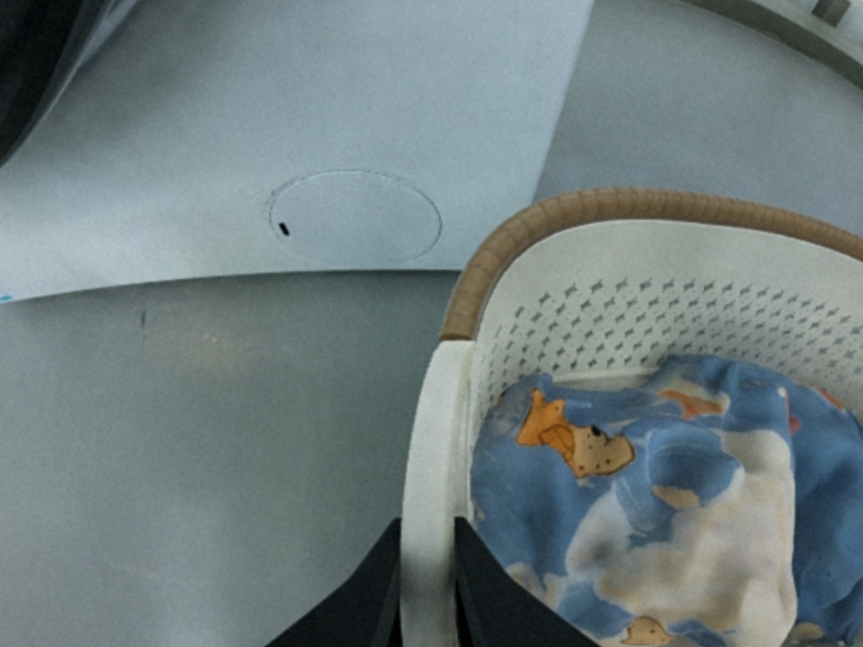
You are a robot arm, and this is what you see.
Estimate the distance from the camera to the blue clothes at (859,497). Measure in metres. Return JSON. Answer: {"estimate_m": 0.141}
How much should the hand move in the plane at right angles to the fingers to point right at the blue clothes at (859,497)? Measure in metres. Return JSON. Positive means right and down. Answer: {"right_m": 0.209, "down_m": 0.032}
How far forward until the jaws are level with the clothes at (639,544)? Measure in metres. Return JSON. Answer: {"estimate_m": 0.032}
Does reaching the clothes at (639,544) mean moving the hand left or right? Return JSON. Answer: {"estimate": "right"}
